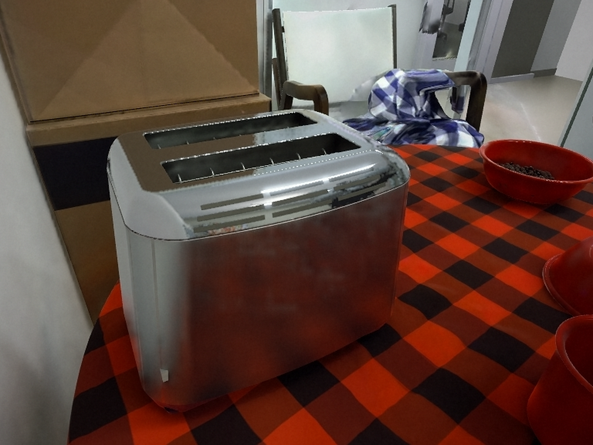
Q: How much larger is the depth of the surface at x=547, y=215 than that of the silver toaster at x=207, y=253? I need it in cm.
A: 36.5 centimetres.
Q: Distance of the red bowl at x=562, y=165 from the lens? I need it in cm.
A: 66.5 centimetres.
Q: Out of the chair at x=341, y=52 and the surface at x=496, y=350, which is closer in?
A: The surface at x=496, y=350.
Q: How far do you reckon the red bowl at x=562, y=165 is from the silver toaster at x=207, y=253? I need it in cm.
A: 65.9 centimetres.
Q: Tell me which of the surface at x=96, y=148 and the surface at x=283, y=401 sits nearer to the lens.
A: The surface at x=283, y=401.
Q: The surface at x=209, y=100 or the surface at x=361, y=383, which one's closer?
A: The surface at x=361, y=383.
